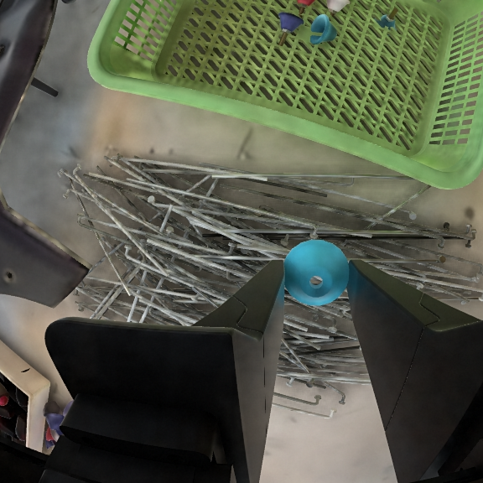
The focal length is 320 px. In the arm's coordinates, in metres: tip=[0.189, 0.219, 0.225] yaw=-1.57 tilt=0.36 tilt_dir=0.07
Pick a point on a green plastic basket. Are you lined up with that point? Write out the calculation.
Green plastic basket: pixel (106, 58)
Going straight down, the gripper lands at: (296, 248)
Error right in the picture ≈ -0.128 m
Error up in the picture ≈ 0.133 m
Picture right, in the arm's axes = (cos(yaw), sin(yaw)) = (cos(-1.57), sin(-1.57)) = (0.001, -1.000)
Picture up, in the arm's axes = (-sin(yaw), cos(yaw)) = (1.000, 0.001)
Move = error right * picture right + error up * picture up = -0.128 * (0.001, -1.000) + 0.133 * (1.000, 0.001) = (0.133, 0.128) m
Goal = tip + move = (0.189, 0.219) + (0.133, 0.128) = (0.322, 0.347) m
Distance to move = sqrt(0.133^2 + 0.128^2) = 0.185 m
Lined up (within 0.02 m)? 0.185 >= 0.02, so no
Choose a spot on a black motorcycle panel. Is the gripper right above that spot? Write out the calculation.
Black motorcycle panel: pixel (25, 259)
Going straight down, the gripper lands at: (296, 248)
Error right in the picture ≈ -0.192 m
Error up in the picture ≈ -0.005 m
Picture right, in the arm's axes = (cos(yaw), sin(yaw)) = (cos(-1.57), sin(-1.57)) = (0.001, -1.000)
Picture up, in the arm's axes = (-sin(yaw), cos(yaw)) = (1.000, 0.001)
Move = error right * picture right + error up * picture up = -0.192 * (0.001, -1.000) + (-0.005) * (1.000, 0.001) = (-0.005, 0.192) m
Goal = tip + move = (0.189, 0.219) + (-0.005, 0.192) = (0.184, 0.411) m
Distance to move = sqrt((-0.005)^2 + 0.192^2) = 0.192 m
Lined up (within 0.02 m)? 0.192 >= 0.02, so no
